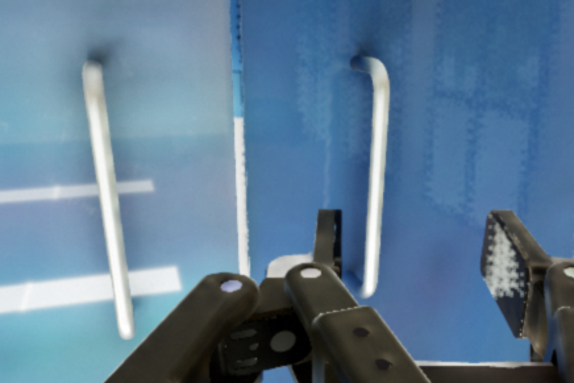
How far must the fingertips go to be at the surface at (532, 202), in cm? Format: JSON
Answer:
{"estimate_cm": 15.5}
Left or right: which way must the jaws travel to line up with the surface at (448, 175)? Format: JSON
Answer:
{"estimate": "right"}
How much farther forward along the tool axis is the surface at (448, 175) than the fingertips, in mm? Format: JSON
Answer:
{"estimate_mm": 104}
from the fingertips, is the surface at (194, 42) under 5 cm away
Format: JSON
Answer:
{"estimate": false}
